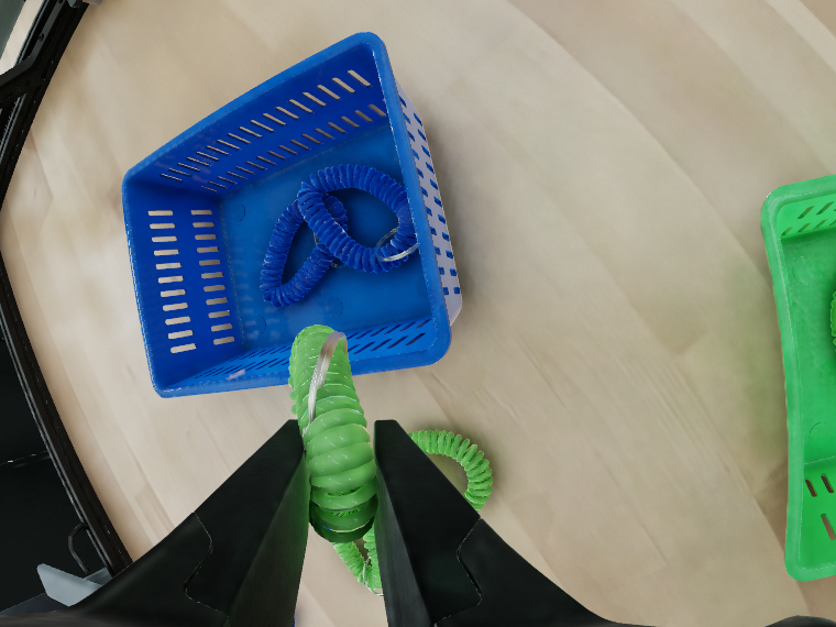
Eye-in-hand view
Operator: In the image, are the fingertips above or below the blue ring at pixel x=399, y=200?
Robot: Below
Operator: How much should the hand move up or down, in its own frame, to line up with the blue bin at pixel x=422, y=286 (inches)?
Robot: Down: 0.4 inches
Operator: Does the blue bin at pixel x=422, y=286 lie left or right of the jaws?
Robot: Right
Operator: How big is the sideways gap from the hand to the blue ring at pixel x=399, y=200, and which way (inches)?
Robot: Right: 0.8 inches
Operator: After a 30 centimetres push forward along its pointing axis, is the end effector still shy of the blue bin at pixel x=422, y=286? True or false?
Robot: False
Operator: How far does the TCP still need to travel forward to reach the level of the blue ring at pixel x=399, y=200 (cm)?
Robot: 13.1 centimetres
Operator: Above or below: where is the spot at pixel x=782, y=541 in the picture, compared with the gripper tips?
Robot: Below
